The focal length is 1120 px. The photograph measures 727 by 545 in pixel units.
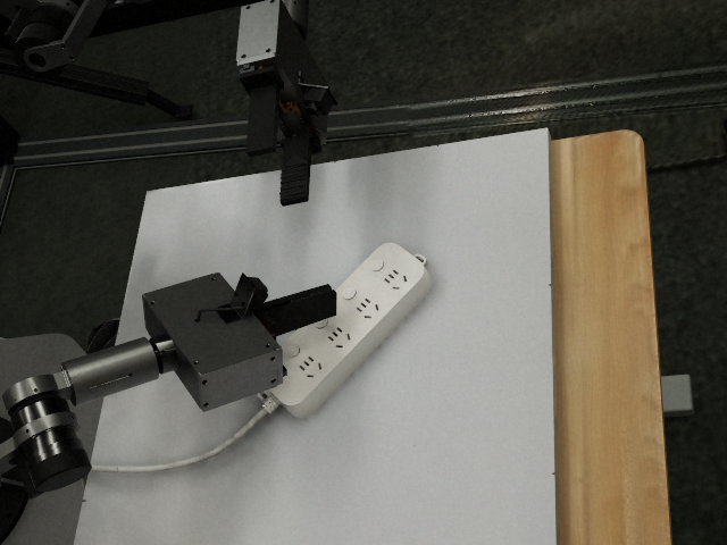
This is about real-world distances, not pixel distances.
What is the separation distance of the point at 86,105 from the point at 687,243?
1.392m

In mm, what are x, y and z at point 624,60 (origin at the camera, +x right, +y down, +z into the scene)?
(483, -393, 2068)

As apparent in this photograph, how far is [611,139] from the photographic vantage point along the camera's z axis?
3.979 feet

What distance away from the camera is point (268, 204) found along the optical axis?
1308mm

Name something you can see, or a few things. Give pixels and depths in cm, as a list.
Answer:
- white power strip (335, 353): 113.1 cm
- white power cord (245, 428): 113.5 cm

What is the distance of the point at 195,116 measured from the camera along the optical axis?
2.385 meters

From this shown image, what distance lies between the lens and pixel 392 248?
1176 mm

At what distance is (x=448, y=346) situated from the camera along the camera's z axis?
1.127 m

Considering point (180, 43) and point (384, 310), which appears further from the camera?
point (180, 43)

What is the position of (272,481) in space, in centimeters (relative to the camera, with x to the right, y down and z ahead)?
(-9.1, 20.9, 111.5)

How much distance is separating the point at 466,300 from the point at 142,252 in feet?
1.375

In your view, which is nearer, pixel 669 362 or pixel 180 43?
pixel 669 362

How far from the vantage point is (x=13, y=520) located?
62.84 inches

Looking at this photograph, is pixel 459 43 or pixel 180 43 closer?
pixel 459 43

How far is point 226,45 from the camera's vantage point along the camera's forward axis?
8.098 ft

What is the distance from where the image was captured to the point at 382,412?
111.3cm

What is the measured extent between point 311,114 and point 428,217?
0.178 meters

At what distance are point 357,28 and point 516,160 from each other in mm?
1215
